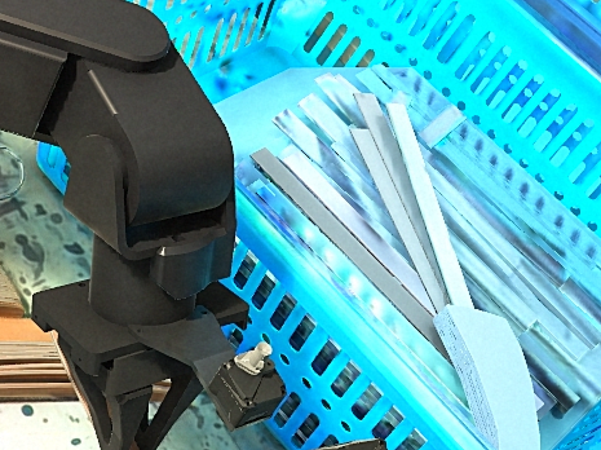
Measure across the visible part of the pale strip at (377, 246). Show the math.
Actual size ≈ 13.8 cm
Edge pixels: (289, 155), (430, 300)
Size in the image = √((430 - 289)² + (300 - 155)²) = 202 px
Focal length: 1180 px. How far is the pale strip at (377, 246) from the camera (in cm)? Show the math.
Distance from the camera = focal length × actual size / size in the image = 1180 × 13.8 / 202 = 80.6 cm
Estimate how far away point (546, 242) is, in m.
0.888
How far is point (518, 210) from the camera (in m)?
0.902
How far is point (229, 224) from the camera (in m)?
0.604
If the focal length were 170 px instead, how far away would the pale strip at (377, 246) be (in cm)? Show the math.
Distance from the camera = focal length × actual size / size in the image = 170 × 13.8 / 202 = 11.6 cm
